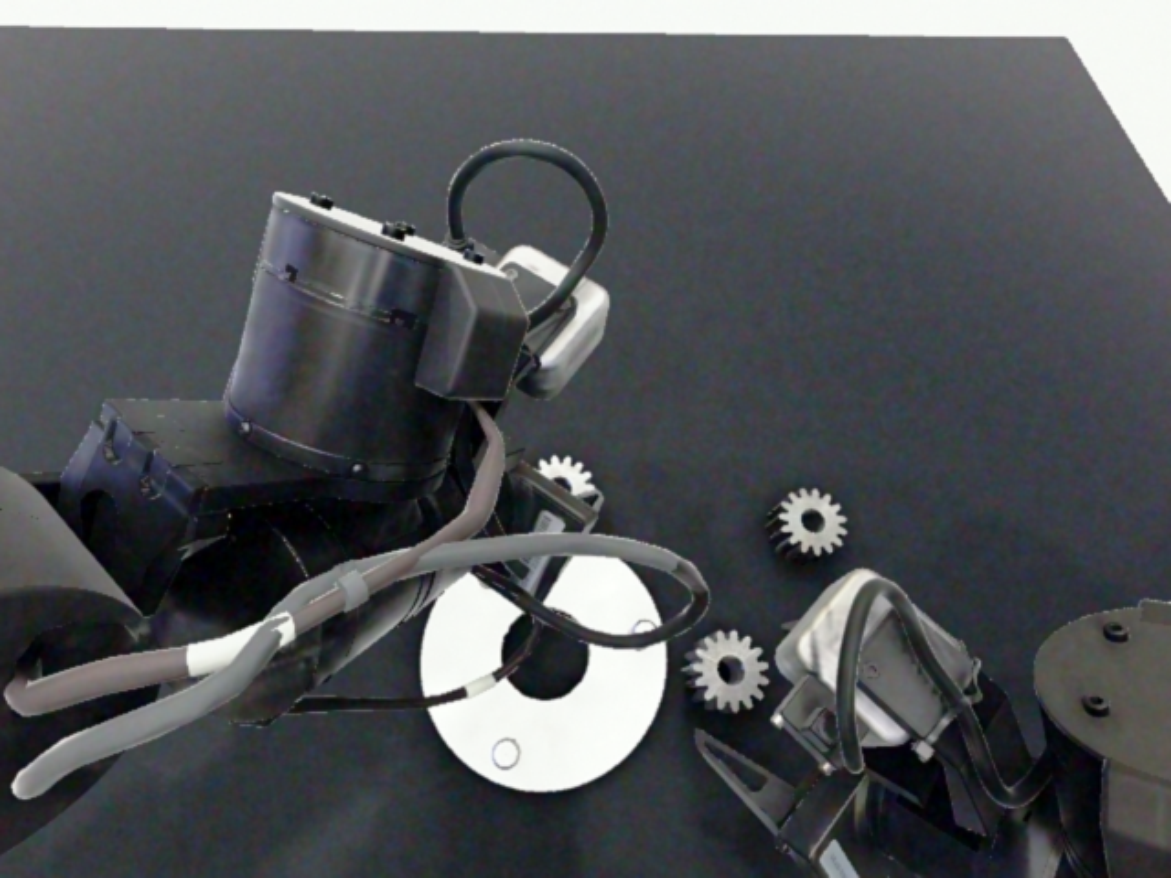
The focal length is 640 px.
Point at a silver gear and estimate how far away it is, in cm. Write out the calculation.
Pixel: (714, 692)
Edge pixels: (725, 632), (725, 712)
Span in pixels = 712 - 632 = 80 px
True span ≈ 4.2 cm
Distance from the camera = focal length × true span / span in pixels = 640 × 4.2 / 80 = 33.6 cm
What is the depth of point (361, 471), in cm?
14.7
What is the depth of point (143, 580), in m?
0.128
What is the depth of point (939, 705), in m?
0.189
